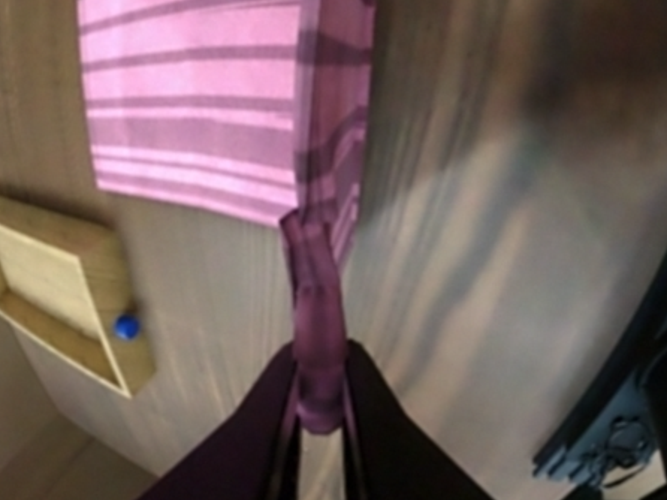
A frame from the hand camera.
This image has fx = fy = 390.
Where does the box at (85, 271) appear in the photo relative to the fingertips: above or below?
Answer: Above
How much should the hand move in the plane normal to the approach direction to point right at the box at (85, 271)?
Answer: 173 mm left, 64 mm down
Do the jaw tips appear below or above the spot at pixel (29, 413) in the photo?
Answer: Above
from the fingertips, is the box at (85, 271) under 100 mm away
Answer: No
